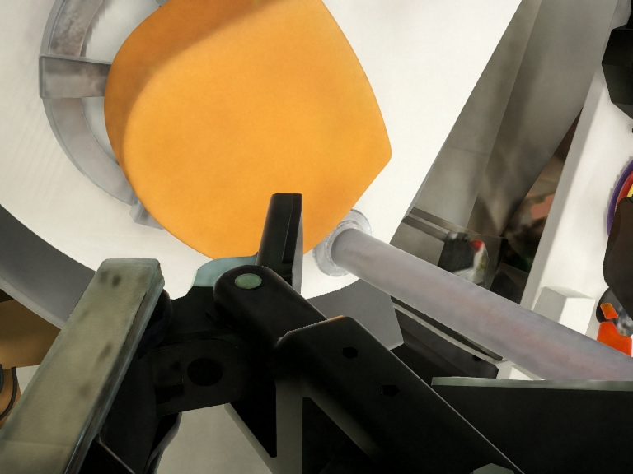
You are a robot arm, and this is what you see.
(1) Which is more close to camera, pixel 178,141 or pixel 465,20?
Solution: Pretty sure it's pixel 178,141.
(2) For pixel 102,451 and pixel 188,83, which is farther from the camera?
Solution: Pixel 188,83 is further away.
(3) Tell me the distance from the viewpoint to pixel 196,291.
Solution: 4.9 in, roughly.
